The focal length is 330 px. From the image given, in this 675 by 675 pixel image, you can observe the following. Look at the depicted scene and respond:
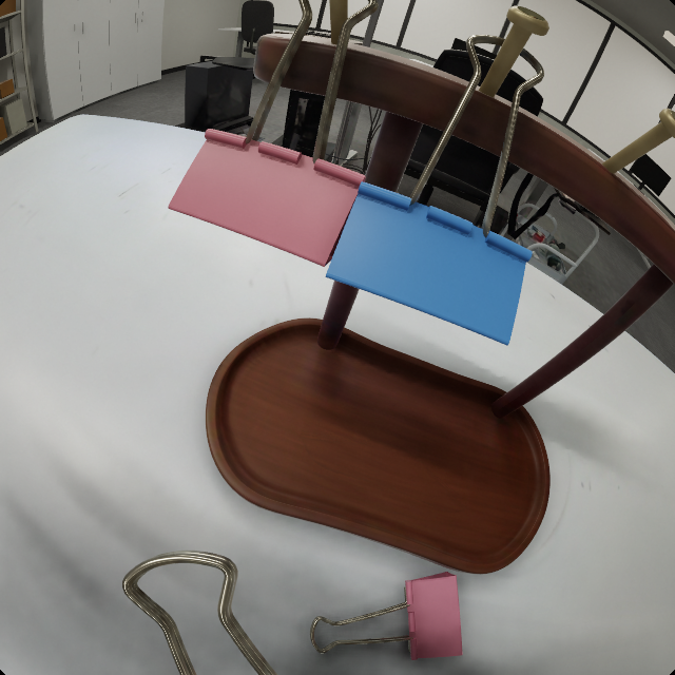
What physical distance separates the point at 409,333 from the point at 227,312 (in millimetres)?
137

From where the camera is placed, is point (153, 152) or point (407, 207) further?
point (153, 152)

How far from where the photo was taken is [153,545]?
0.13m

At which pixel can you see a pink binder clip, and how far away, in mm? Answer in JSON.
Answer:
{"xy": [242, 168], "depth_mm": 81}

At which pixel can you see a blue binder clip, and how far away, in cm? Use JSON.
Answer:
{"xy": [391, 229], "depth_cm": 7.9}

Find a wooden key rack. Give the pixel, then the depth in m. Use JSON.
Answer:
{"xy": [277, 394], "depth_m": 0.191}

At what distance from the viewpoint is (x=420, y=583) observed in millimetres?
137

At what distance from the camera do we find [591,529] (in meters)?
0.17

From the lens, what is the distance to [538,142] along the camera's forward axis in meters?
0.07

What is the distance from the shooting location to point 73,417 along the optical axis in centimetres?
15.2

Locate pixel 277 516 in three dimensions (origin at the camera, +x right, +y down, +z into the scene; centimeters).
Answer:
(-3.2, 9.5, 15.4)

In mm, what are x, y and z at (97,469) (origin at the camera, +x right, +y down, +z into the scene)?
(-137, 76, 141)

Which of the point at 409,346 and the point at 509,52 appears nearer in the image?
the point at 509,52

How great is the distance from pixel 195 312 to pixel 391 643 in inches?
9.67

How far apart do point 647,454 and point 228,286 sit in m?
0.46

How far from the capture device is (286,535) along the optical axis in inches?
5.88

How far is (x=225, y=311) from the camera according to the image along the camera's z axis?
0.22 meters

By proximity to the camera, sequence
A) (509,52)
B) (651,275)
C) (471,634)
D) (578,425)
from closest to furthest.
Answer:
(509,52) < (651,275) < (471,634) < (578,425)

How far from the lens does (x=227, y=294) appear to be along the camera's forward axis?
0.23 m

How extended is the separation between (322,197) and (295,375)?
0.444 feet
